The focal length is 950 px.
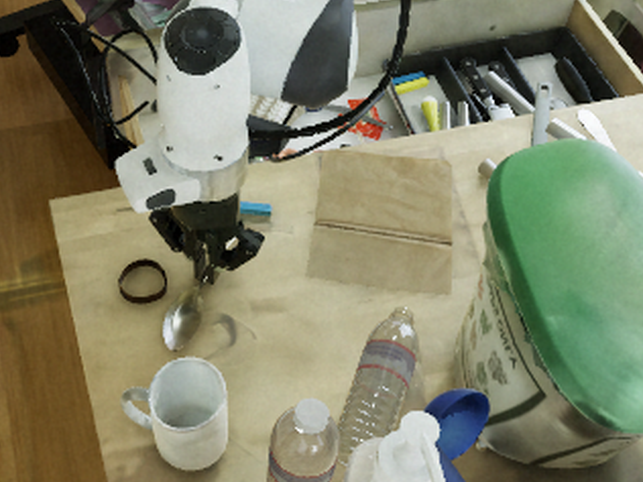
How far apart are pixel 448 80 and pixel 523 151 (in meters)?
0.65

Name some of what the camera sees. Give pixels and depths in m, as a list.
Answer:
- drawer (517, 13): 1.629 m
- metal spoon (182, 320): 1.061 m
- white mug (171, 405): 0.964 m

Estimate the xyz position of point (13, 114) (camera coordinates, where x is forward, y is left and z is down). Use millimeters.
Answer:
(2485, 829, -342)

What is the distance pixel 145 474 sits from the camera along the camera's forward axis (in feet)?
3.10

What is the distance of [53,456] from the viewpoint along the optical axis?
1.89 metres

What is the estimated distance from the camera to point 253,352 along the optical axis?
104.7 cm

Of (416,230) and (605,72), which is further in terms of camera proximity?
(605,72)

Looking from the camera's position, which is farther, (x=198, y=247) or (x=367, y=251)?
(x=367, y=251)

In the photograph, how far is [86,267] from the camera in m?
1.10

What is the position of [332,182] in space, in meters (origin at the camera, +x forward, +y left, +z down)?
(1.213, -0.012, -0.074)

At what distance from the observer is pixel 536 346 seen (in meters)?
0.86

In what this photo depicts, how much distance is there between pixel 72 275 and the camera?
1.09 metres

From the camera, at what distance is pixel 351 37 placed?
90.1 centimetres

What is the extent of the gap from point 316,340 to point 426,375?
12.5cm

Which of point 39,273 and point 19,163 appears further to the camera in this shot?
point 19,163

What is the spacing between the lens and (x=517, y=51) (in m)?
1.66

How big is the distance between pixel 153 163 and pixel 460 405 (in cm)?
36.9

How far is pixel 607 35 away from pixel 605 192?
29.69 inches
